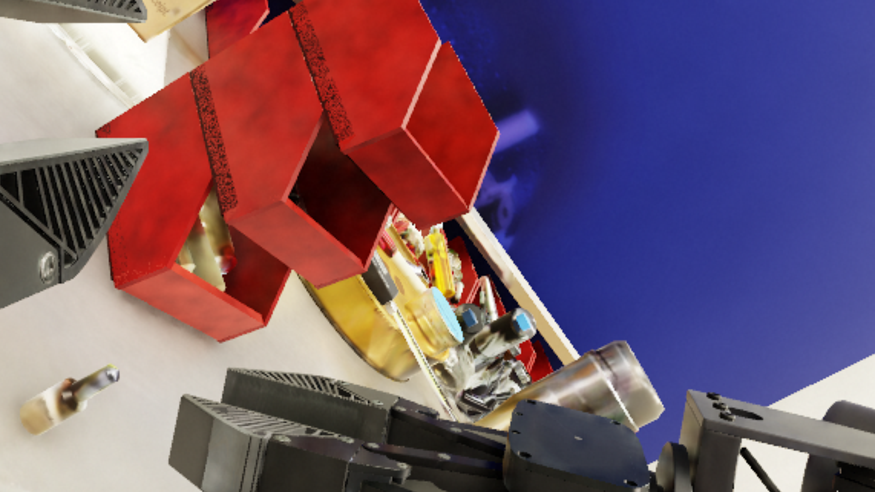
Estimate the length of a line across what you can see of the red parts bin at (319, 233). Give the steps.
Actual span ≈ 15.9 cm
Opposite edges: (220, 52), (345, 278)
Span in pixels = √((345 − 220)² + (278 − 52)²) = 258 px
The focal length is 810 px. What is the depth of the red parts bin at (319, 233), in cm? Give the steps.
Distance = focal length × actual span / span in pixels = 810 × 15.9 / 258 = 49.9 cm
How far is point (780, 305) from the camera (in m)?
1.471
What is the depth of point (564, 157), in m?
1.151
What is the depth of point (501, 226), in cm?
120.6
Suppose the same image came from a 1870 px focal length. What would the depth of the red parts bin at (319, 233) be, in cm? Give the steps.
Distance = focal length × actual span / span in pixels = 1870 × 15.9 / 258 = 115.2 cm
